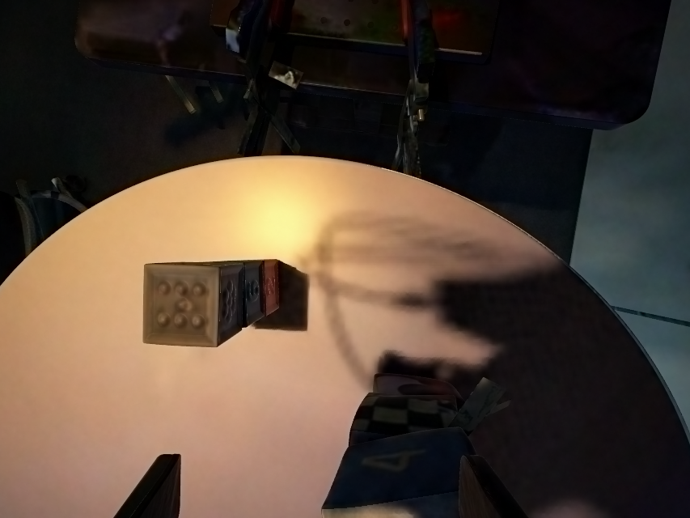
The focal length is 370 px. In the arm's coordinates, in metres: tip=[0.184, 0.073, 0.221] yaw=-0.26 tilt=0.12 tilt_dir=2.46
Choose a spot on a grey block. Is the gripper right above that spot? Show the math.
Grey block: pixel (168, 303)
Going straight down, the gripper lands at: (348, 314)
Gap right in the picture ≈ -0.118 m
Gap up in the picture ≈ 0.035 m
Picture right, in the arm's axes = (cos(yaw), sin(yaw)) = (cos(-0.26), sin(-0.26)) = (0.966, -0.257)
Picture up, in the arm's axes = (-sin(yaw), cos(yaw)) = (0.257, 0.966)
Move = gap right · picture right + gap up · picture up = -0.118 · (0.966, -0.257) + 0.035 · (0.257, 0.966) = (-0.105, 0.064) m
New position = tip + move = (0.184, 0.073) + (-0.105, 0.064) = (0.079, 0.137) m
Distance to move = √((-0.105)² + 0.064²) = 0.123 m
Lined up (within 0.02 m)? 0.123 ≥ 0.02, so no
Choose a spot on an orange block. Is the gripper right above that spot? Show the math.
Orange block: pixel (269, 305)
Going straight down, the gripper lands at: (348, 314)
Gap right in the picture ≈ -0.079 m
Gap up in the picture ≈ 0.014 m
Picture right, in the arm's axes = (cos(yaw), sin(yaw)) = (cos(-0.26), sin(-0.26)) = (0.966, -0.257)
Picture up, in the arm's axes = (-sin(yaw), cos(yaw)) = (0.257, 0.966)
Move = gap right · picture right + gap up · picture up = -0.079 · (0.966, -0.257) + 0.014 · (0.257, 0.966) = (-0.073, 0.034) m
New position = tip + move = (0.184, 0.073) + (-0.073, 0.034) = (0.111, 0.107) m
Distance to move = √((-0.073)² + 0.034²) = 0.081 m
Lined up (within 0.02 m)? 0.081 ≥ 0.02, so no
